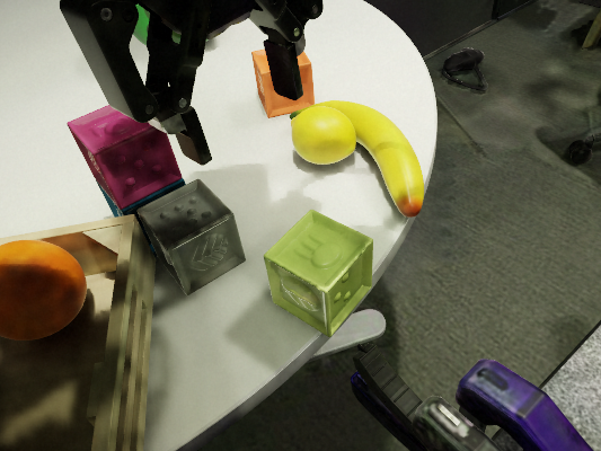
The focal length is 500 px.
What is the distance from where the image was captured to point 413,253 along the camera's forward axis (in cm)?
135.1

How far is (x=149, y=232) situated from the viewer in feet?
1.29

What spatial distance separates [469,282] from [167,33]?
1144 mm

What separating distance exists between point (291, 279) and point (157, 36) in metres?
0.17

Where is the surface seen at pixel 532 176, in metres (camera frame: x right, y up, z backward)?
(0.716, 0.151, -1.516)

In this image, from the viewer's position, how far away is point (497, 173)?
5.066 ft

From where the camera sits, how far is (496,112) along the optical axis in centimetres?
177.5

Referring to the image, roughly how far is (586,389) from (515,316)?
0.99m

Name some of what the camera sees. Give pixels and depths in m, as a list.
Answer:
- yellow lemon [325,143]: 0.444 m
- yellow banana [378,126]: 0.453 m
- gray block [184,241]: 0.351 m
- orange fruit [25,271]: 0.323 m
- lime green block [303,280]: 0.316 m

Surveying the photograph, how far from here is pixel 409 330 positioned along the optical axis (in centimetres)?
118.2

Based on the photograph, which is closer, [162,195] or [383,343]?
[162,195]

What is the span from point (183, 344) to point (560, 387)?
24.1 cm

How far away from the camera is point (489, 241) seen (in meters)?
1.35

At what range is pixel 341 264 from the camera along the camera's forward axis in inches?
12.86

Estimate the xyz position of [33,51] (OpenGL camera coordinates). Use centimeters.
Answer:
(-38.5, 25.1, -73.2)

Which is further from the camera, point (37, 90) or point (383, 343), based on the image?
point (383, 343)

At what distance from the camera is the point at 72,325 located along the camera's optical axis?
0.37 meters

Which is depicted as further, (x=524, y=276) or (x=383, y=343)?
(x=524, y=276)
